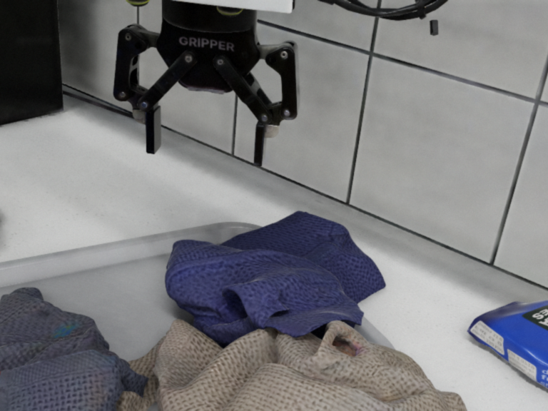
the blue cloth seen at (314, 271) camera distance ... 62.3 cm
camera-nearest of the point at (242, 310) and the point at (65, 54) ... the point at (242, 310)
point-to-point distance the blue cloth seen at (314, 271)–the point at (242, 310) ... 7.5 cm
depth of the point at (309, 6) ... 82.7 cm
the point at (467, 66) depth estimate ... 72.3 cm
the point at (169, 61) camera range ... 54.8 cm
range the point at (309, 6) to the point at (467, 66) ... 21.7 cm
further back: the point at (212, 147) or the point at (312, 6) ... the point at (212, 147)
